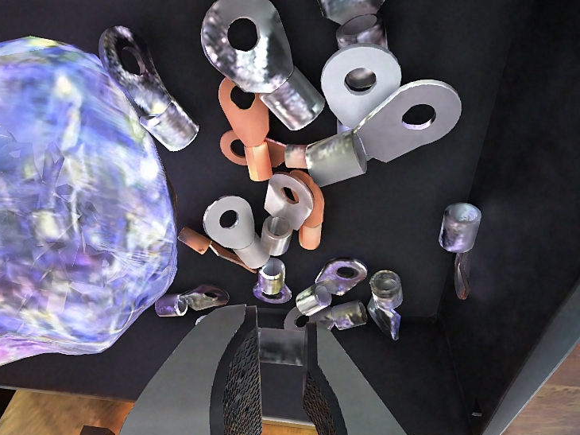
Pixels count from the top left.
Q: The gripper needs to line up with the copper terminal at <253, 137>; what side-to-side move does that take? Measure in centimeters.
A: 1.0 left
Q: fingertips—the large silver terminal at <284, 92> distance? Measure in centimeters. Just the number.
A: 6.7
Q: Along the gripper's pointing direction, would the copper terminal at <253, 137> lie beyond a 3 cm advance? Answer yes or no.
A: yes
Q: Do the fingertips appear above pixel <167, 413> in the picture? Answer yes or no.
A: yes
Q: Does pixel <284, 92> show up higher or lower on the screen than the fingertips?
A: higher
